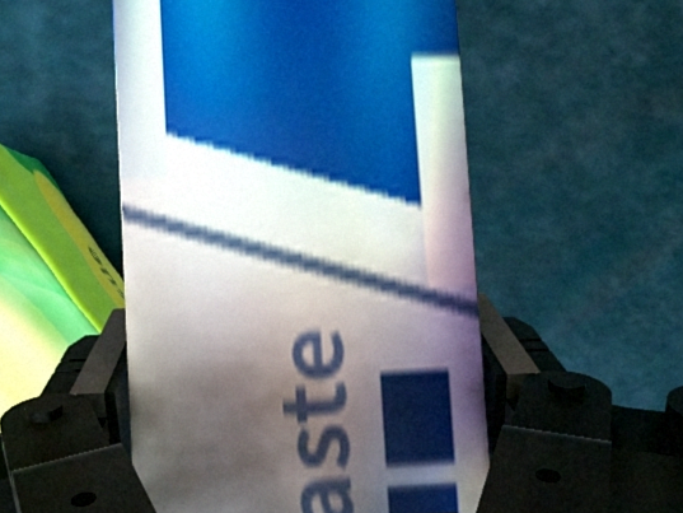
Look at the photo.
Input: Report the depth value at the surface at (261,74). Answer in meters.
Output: 0.12 meters, roughly.
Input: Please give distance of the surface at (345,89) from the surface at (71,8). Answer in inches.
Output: 8 inches
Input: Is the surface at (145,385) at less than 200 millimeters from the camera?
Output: Yep
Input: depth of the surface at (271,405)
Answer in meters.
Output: Around 0.12 meters.
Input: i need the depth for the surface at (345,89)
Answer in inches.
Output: Approximately 5 inches.
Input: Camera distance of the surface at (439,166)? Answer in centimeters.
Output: 12 centimeters or so.
